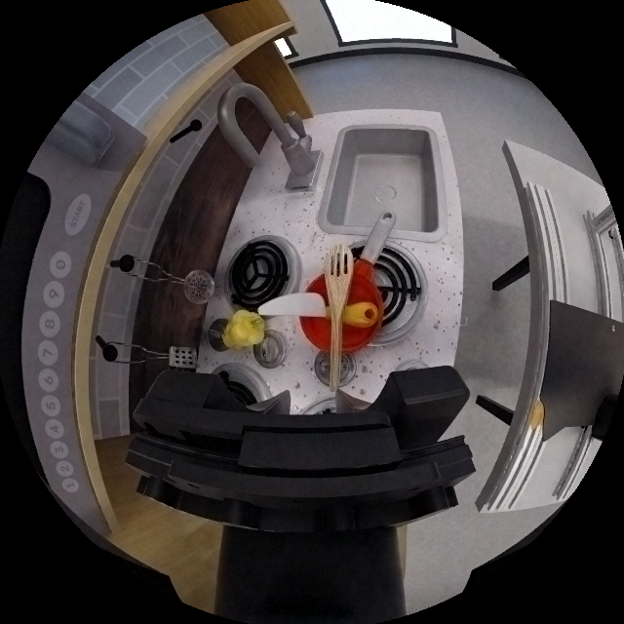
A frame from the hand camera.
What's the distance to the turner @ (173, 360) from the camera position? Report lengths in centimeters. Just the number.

24.1

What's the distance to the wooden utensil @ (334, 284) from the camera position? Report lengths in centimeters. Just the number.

22.7

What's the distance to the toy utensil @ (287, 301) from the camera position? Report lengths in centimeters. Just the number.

23.9

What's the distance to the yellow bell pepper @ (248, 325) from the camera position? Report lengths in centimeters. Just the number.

26.5

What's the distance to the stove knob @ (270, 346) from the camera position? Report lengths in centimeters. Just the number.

28.5

